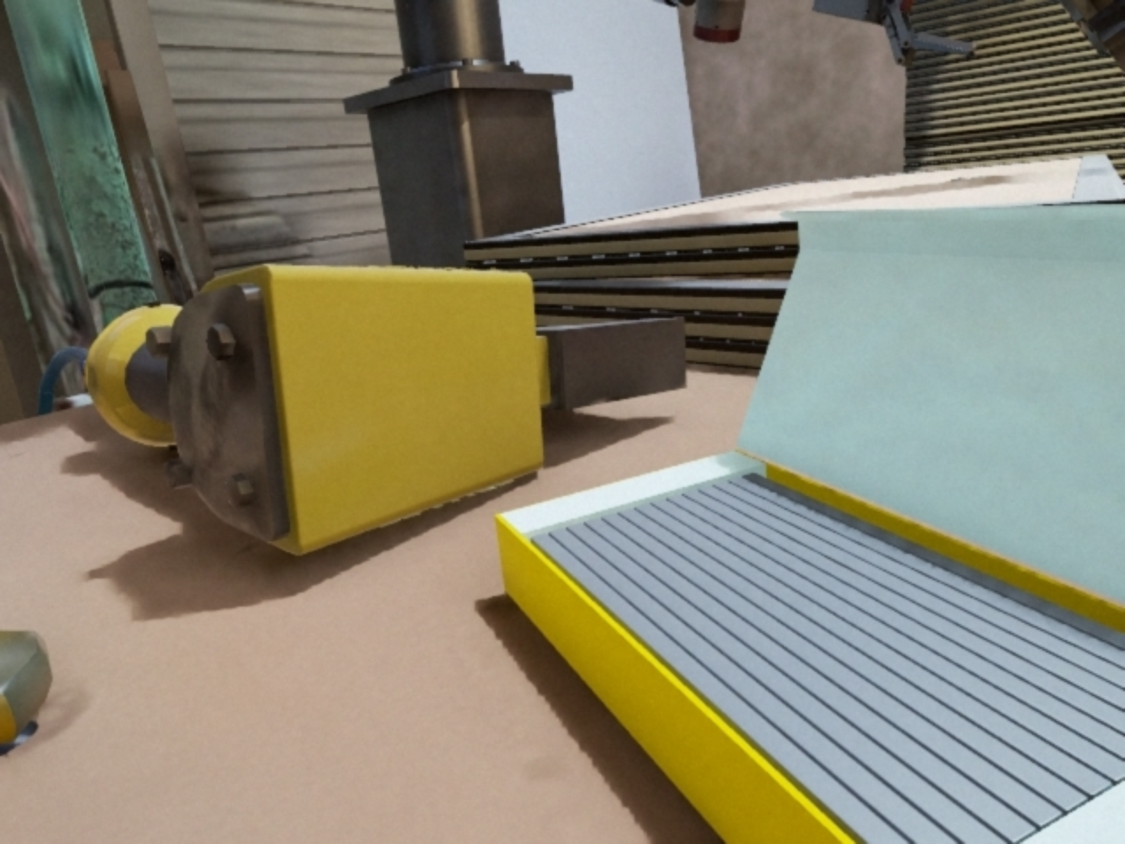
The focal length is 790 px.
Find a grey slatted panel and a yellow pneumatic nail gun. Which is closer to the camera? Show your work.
Grey slatted panel: at (953, 677), depth ~ 10.4 cm
Yellow pneumatic nail gun: at (289, 451), depth ~ 17.9 cm
Comparison: 10.4 < 17.9
Answer: grey slatted panel
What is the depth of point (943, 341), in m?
0.148
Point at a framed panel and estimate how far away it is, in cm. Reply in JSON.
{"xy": [682, 261], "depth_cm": 38.2}
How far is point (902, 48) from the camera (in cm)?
92.4
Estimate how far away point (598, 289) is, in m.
0.389
